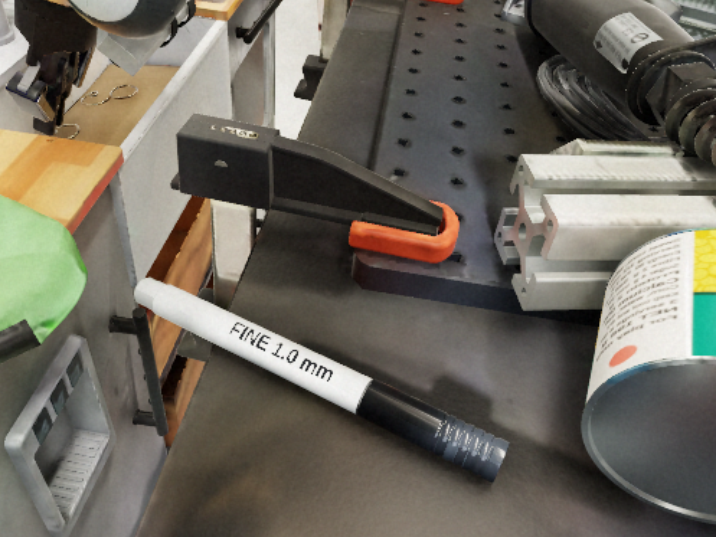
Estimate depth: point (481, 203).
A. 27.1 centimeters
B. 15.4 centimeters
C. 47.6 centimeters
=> A
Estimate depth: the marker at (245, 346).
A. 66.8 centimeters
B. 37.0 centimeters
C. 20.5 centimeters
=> C
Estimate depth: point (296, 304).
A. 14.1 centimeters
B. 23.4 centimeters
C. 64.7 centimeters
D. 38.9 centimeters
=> B
